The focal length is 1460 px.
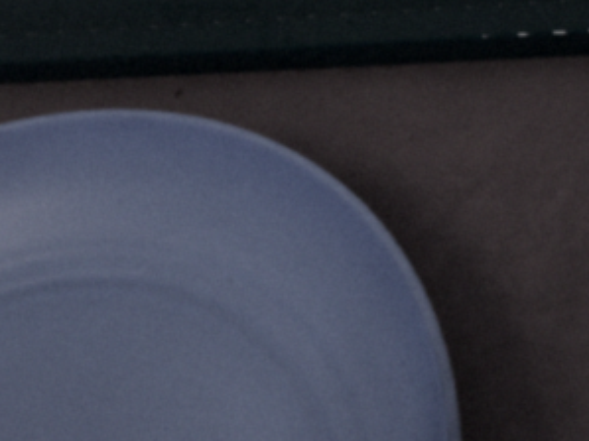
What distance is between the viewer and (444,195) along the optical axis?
1.005 feet

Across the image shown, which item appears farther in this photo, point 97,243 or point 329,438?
point 97,243

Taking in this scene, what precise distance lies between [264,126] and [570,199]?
0.258 feet

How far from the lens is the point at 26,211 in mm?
330

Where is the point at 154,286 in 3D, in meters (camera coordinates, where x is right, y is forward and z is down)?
(-0.029, 0.312, 0.014)

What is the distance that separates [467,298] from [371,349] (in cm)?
2.6

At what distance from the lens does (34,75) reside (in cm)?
37.4

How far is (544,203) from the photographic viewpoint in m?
0.30

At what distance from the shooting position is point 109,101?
1.191ft

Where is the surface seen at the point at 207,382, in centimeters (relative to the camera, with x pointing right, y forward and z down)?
(-1.7, 29.1, 3.2)

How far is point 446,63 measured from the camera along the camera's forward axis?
13.01 inches

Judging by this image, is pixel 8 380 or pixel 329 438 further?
pixel 8 380

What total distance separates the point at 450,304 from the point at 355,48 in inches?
2.93

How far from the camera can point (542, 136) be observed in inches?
12.08

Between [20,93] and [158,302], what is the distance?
0.09 meters

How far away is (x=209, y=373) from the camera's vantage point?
11.51 inches

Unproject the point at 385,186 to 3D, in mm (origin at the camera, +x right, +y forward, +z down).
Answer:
(19, 314, -7)

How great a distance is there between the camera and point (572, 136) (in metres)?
0.30

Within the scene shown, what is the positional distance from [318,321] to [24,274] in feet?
0.25

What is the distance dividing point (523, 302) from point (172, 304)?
7.4cm
